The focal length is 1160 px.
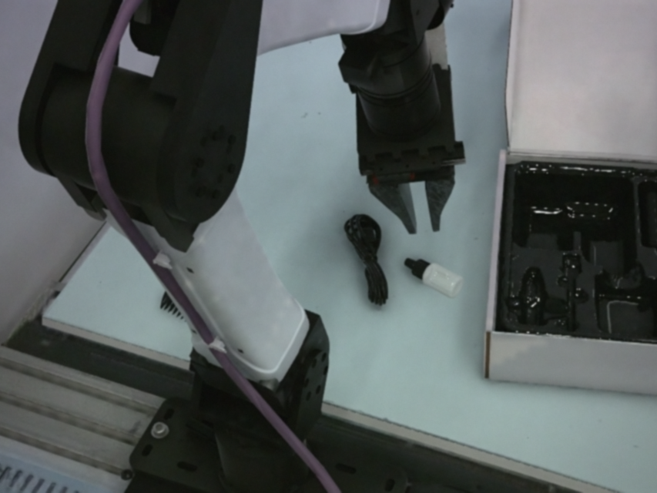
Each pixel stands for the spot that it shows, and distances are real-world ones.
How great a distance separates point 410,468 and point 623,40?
1.548ft

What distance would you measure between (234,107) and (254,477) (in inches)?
13.39

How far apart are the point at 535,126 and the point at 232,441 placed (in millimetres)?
427

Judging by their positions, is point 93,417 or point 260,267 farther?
point 93,417

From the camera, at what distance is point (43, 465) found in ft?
2.93

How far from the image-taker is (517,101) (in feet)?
3.49

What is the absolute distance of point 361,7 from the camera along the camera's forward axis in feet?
2.26

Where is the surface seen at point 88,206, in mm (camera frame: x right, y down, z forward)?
(-122, -20, 590)

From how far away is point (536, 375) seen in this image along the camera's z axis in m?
0.91

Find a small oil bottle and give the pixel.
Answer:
(438, 280)

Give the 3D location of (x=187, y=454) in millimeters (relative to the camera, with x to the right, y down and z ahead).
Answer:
(-105, 154, 865)

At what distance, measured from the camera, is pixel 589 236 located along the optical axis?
101.7 cm

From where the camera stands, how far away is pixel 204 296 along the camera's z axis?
0.65 m

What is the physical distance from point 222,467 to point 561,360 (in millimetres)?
272

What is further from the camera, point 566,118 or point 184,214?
point 566,118

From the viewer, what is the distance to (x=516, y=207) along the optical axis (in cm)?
99.9

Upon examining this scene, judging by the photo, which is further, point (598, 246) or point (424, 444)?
point (598, 246)

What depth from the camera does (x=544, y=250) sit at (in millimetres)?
953
